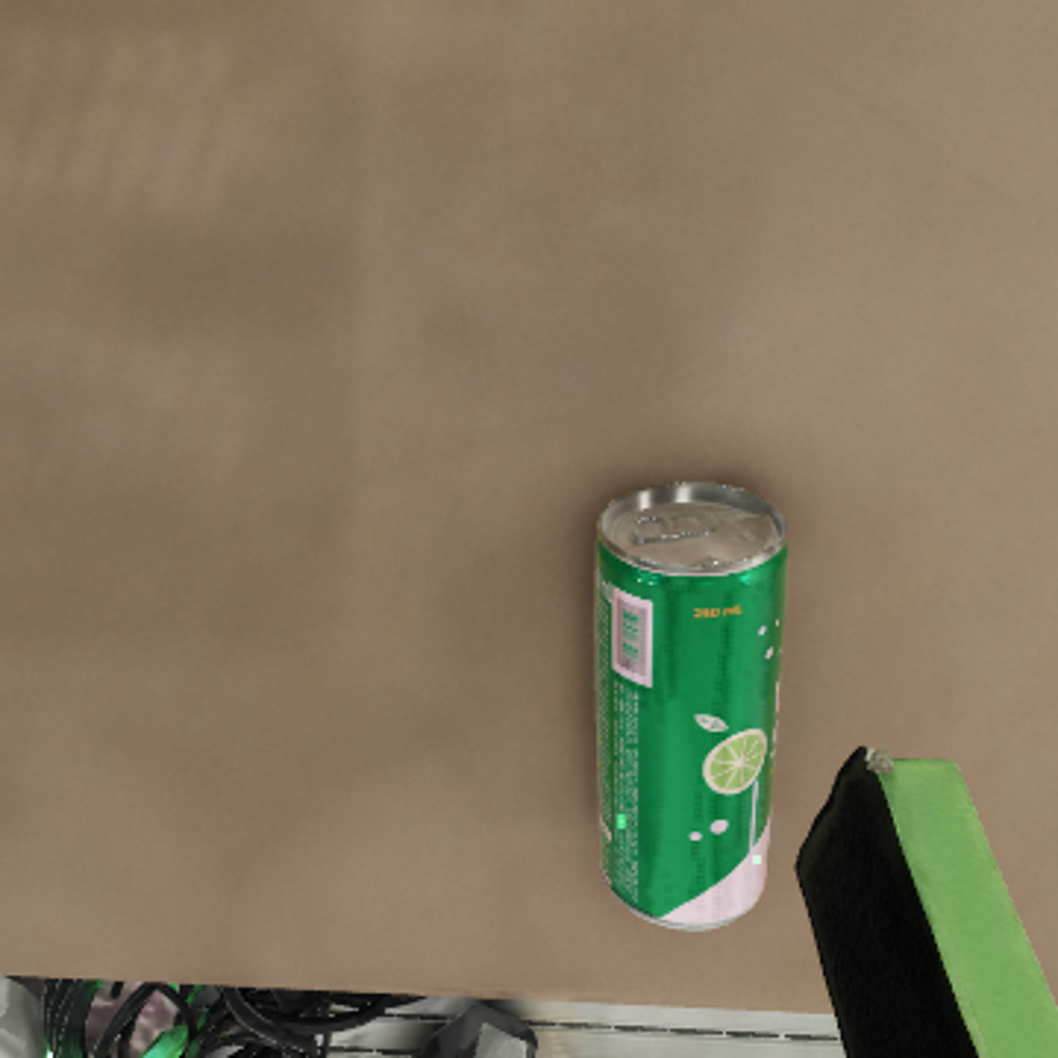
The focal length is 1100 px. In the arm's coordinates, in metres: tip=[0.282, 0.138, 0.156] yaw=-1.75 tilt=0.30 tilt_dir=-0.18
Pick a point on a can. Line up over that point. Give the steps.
Can: at (692, 603)
Spot straight below the gripper: (387, 251)
Offset right in the image ≈ 0.080 m
Offset up in the image ≈ -0.080 m
Image right, in the arm's axes = (cos(yaw), sin(yaw)) = (cos(-1.75), sin(-1.75)) = (-0.178, -0.984)
Image up, in the arm's axes = (-sin(yaw), cos(yaw)) = (0.984, -0.178)
Move = offset right · image right + offset up · image up = 0.080 · (-0.178, -0.984) + (-0.080) · (0.984, -0.178) = (-0.093, -0.064) m
Goal = tip + move = (0.282, 0.138) + (-0.093, -0.064) = (0.189, 0.074) m
Distance to move = √((-0.093)² + (-0.064)²) = 0.113 m
Already lined up (within 0.02 m)? 0.113 ≥ 0.02, so no
